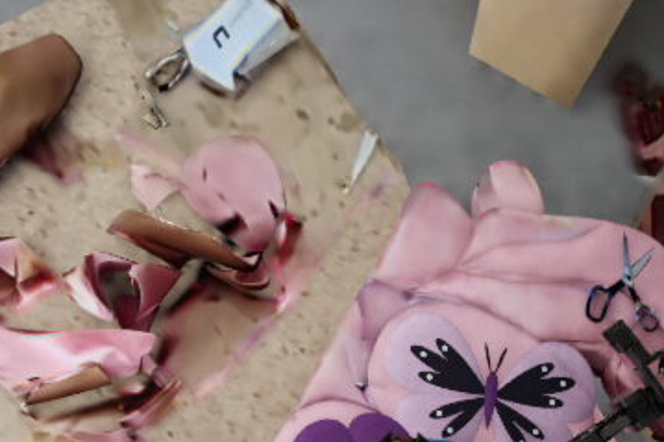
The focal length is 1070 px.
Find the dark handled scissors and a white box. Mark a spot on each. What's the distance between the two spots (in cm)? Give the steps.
Dark handled scissors: at (614, 287), depth ≈ 192.4 cm
White box: at (243, 21), depth ≈ 207.0 cm
Gap in the image plane ≈ 86.1 cm
Depth gap = 207.0 - 192.4 = 14.6 cm
Straight-line distance = √(gap in the image plane² + depth gap²) = √(86.1² + 14.6²) = 87.3 cm
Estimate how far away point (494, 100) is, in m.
3.318
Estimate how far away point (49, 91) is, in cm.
192.5
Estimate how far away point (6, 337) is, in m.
1.782
